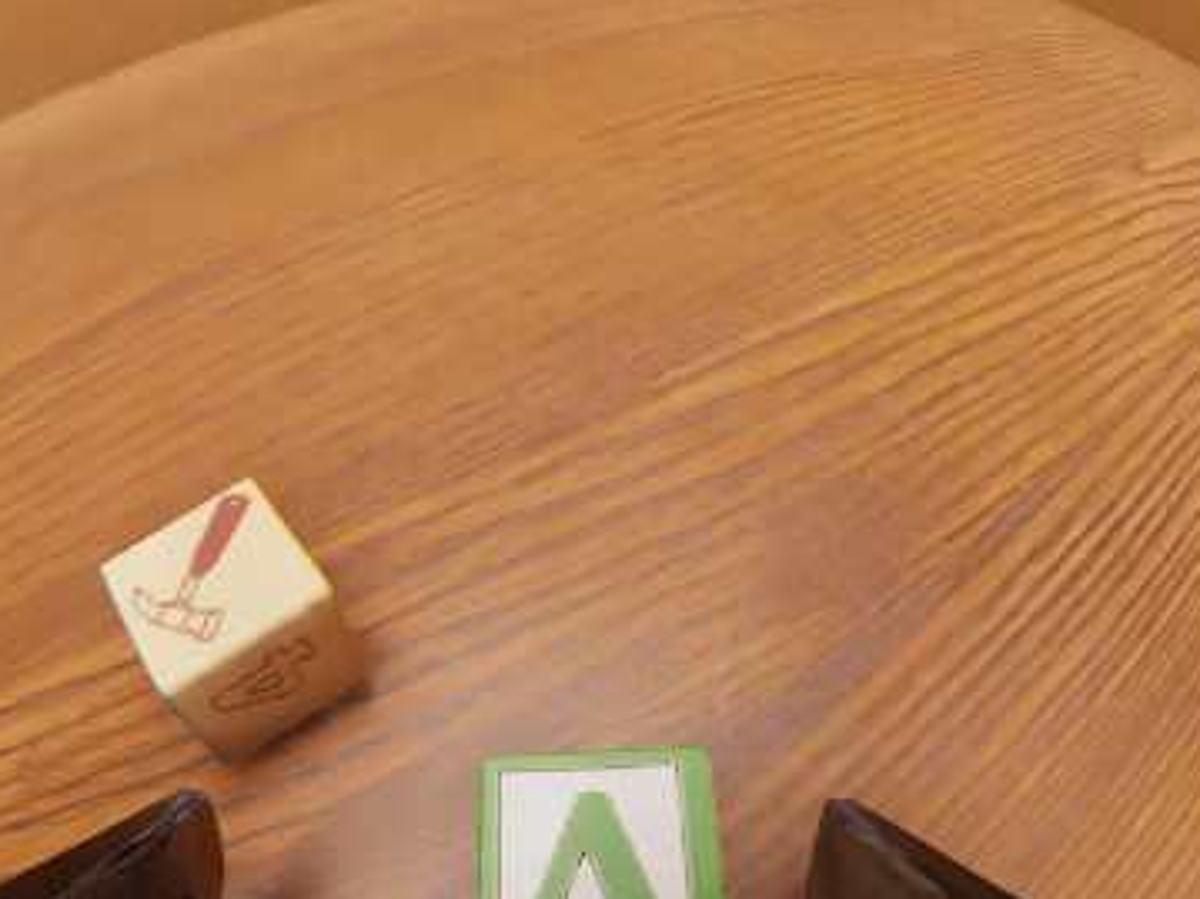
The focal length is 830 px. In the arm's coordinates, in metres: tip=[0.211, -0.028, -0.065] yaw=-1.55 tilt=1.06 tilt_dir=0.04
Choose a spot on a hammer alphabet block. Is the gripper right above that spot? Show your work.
Hammer alphabet block: at (235, 576)
Where the gripper would land: (519, 890)
Offset right in the image ≈ -0.042 m
Offset up in the image ≈ 0.039 m
Image right, in the arm's axes = (cos(yaw), sin(yaw)) = (cos(-1.55), sin(-1.55)) = (0.021, -1.000)
Image up, in the arm's axes = (-sin(yaw), cos(yaw)) = (1.000, 0.021)
Move = offset right × image right + offset up × image up = -0.042 × (0.021, -1.000) + 0.039 × (1.000, 0.021) = (0.038, 0.043) m
Goal = tip + move = (0.211, -0.028) + (0.038, 0.043) = (0.249, 0.015) m
Length of the move = √(0.038² + 0.043²) = 0.057 m
Lined up (within 0.02 m)? 0.057 ≥ 0.02, so no
